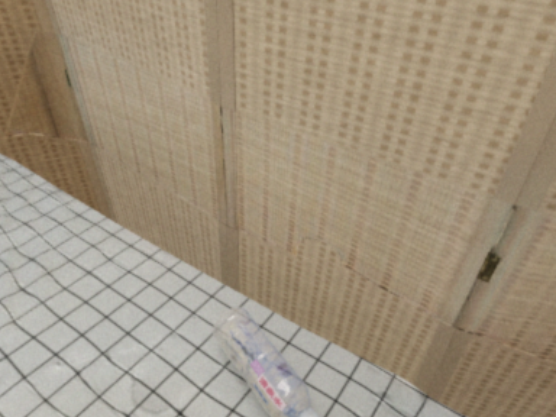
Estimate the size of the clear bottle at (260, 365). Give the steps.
Actual size ≈ 16.0 cm
Edges: (221, 315), (299, 414)
Size in the image = √((299 − 221)² + (414 − 315)²) = 126 px
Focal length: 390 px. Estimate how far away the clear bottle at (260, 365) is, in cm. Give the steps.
Distance = focal length × actual size ÷ size in the image = 390 × 16.0 ÷ 126 = 49.5 cm
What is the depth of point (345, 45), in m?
0.556
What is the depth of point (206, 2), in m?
0.625
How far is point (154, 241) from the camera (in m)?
1.242
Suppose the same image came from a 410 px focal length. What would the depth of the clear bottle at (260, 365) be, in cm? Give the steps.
Distance = focal length × actual size ÷ size in the image = 410 × 16.0 ÷ 126 = 52.1 cm
